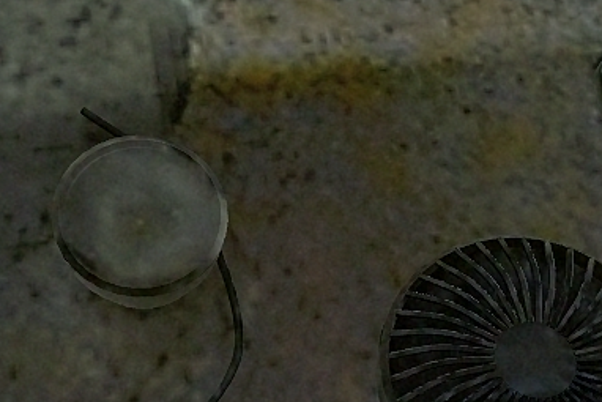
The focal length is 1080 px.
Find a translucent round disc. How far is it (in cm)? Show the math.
Position in the image: (126, 230)
Endpoints: (59, 180), (217, 258)
Size in pixels = sqrt((217 - 59)**2 + (258 - 180)**2) = 176 px
Physical size ~ 12.0 cm
Depth = focal length * physical size / size in pixels = 1080 * 12.0 / 176 = 73.6 cm
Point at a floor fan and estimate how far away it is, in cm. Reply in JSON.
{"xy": [569, 396], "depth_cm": 72.1}
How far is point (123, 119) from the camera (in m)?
0.839
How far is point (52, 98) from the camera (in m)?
0.837
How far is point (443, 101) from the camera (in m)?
0.876
